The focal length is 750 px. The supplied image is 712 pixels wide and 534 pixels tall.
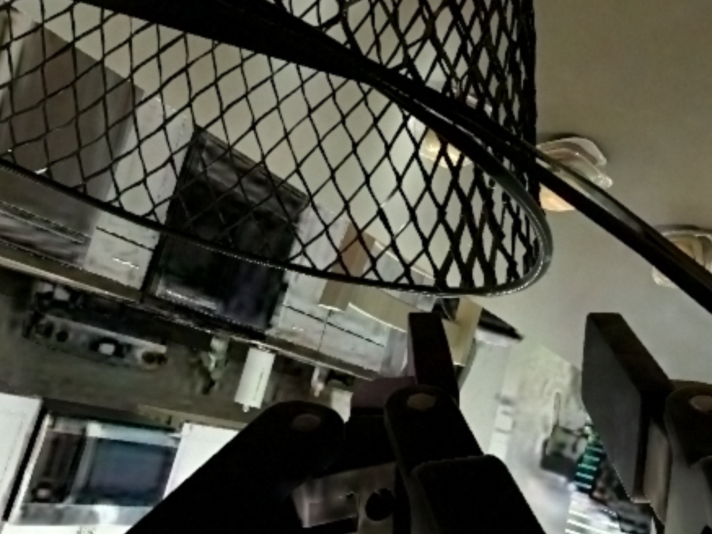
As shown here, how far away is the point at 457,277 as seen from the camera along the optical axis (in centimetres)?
78.4

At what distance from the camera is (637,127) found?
1.076ft

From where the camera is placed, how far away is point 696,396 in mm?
124

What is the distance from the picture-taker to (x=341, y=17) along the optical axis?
0.10 metres

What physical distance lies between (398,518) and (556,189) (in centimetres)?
6.3

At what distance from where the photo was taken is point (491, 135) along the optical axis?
89 millimetres

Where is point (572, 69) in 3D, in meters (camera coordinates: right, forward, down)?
(0.085, 0.292, -0.078)

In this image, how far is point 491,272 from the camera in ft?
0.64

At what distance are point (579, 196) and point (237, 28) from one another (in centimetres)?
4.5

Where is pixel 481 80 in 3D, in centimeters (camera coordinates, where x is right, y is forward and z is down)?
(2.1, 12.2, -3.1)

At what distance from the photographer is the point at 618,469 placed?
0.14 meters

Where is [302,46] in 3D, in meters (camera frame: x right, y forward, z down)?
(-0.006, 0.086, -0.026)

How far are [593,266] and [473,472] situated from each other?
0.52 meters

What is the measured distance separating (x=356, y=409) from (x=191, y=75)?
320mm

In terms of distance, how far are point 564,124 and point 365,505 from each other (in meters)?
0.26

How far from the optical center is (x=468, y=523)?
89mm

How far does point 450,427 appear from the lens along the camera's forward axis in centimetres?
11.5
